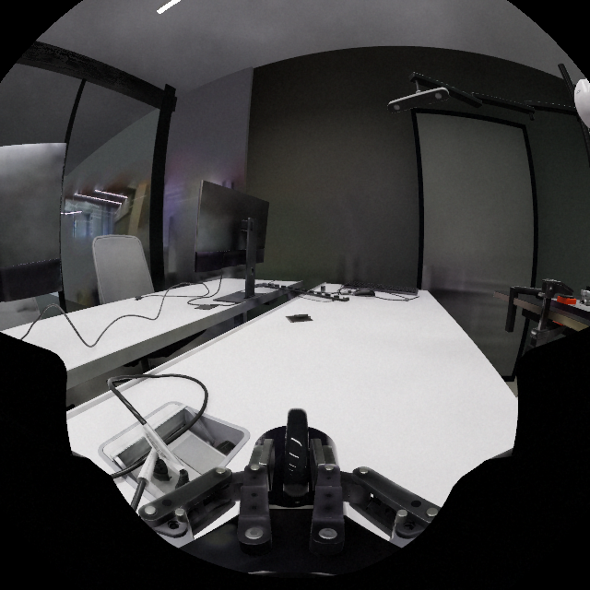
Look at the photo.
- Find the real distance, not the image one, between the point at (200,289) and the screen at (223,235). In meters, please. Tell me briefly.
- About 0.56m apart.
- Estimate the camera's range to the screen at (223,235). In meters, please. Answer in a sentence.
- I'd say 0.96m.
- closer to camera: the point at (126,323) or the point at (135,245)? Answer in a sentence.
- That's the point at (126,323).
